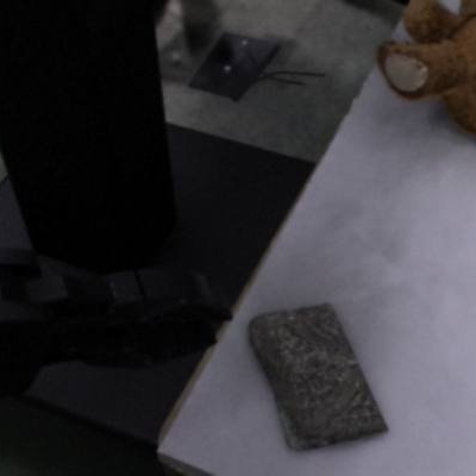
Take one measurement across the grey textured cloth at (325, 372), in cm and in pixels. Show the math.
Physical size ≈ 7.8 cm
Endpoints: (273, 393), (356, 360)
Apparent size = √((356 − 273)² + (393 − 360)²) = 89 px
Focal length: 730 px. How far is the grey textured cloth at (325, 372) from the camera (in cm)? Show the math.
Distance = focal length × physical size / apparent size = 730 × 7.8 / 89 = 64.0 cm
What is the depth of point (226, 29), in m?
2.098
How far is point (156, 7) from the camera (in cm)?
217.2
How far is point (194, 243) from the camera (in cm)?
111.5
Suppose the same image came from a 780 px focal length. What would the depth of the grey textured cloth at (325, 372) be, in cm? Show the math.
Distance = focal length × physical size / apparent size = 780 × 7.8 / 89 = 68.4 cm
